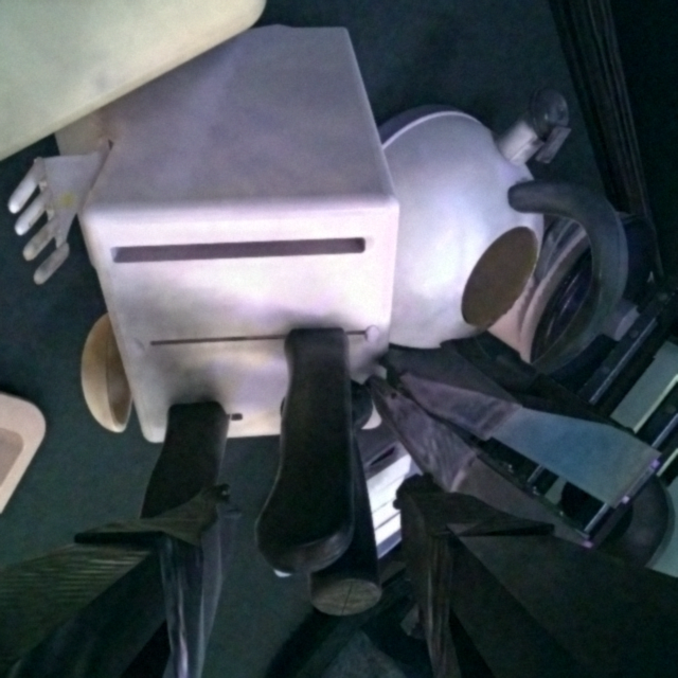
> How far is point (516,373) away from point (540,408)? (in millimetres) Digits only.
29
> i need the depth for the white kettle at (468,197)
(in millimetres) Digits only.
272
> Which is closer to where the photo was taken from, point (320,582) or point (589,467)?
point (320,582)
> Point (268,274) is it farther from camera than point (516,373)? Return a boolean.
false
